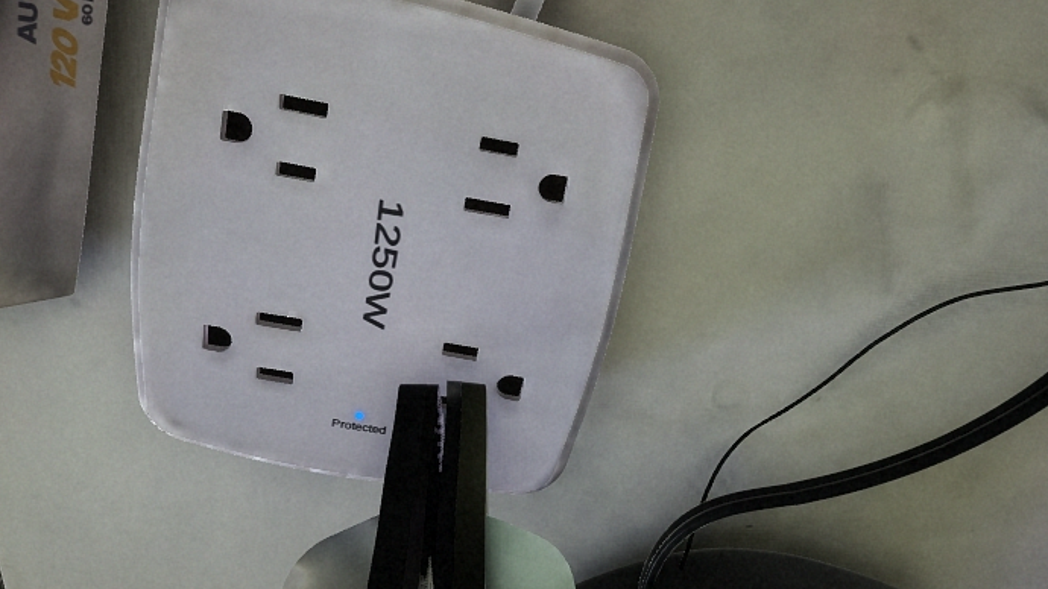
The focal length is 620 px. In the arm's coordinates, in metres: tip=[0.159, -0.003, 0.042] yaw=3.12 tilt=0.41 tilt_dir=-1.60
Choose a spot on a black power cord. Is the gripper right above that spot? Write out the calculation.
Black power cord: at (860, 478)
Where the gripper would land: (449, 368)
Error right in the picture ~ 0.099 m
Error up in the picture ~ -0.033 m
Picture right, in the arm's axes = (cos(yaw), sin(yaw)) = (cos(3.12), sin(3.12)) = (-1.000, 0.022)
Picture up, in the arm's axes = (-sin(yaw), cos(yaw)) = (-0.022, -1.000)
Move = error right * picture right + error up * picture up = 0.099 * (-1.000, 0.022) + (-0.033) * (-0.022, -1.000) = (-0.098, 0.035) m
New position = tip + move = (0.159, -0.003) + (-0.098, 0.035) = (0.061, 0.032) m
Length of the move = sqrt((-0.098)**2 + 0.035**2) = 0.104 m
Lined up (within 0.02 m)? 0.104 >= 0.02, so no
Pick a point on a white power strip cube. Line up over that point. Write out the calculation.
White power strip cube: at (456, 201)
Where the gripper would land: (449, 368)
Error right in the picture ~ 0.002 m
Error up in the picture ~ 0.037 m
Picture right, in the arm's axes = (cos(yaw), sin(yaw)) = (cos(3.12), sin(3.12)) = (-1.000, 0.022)
Picture up, in the arm's axes = (-sin(yaw), cos(yaw)) = (-0.022, -1.000)
Move = error right * picture right + error up * picture up = 0.002 * (-1.000, 0.022) + 0.037 * (-0.022, -1.000) = (-0.003, -0.037) m
New position = tip + move = (0.159, -0.003) + (-0.003, -0.037) = (0.156, -0.040) m
Length of the move = sqrt((-0.003)**2 + (-0.037)**2) = 0.037 m
Lined up to begin with (within 0.02 m)? 0.037 >= 0.02, so no
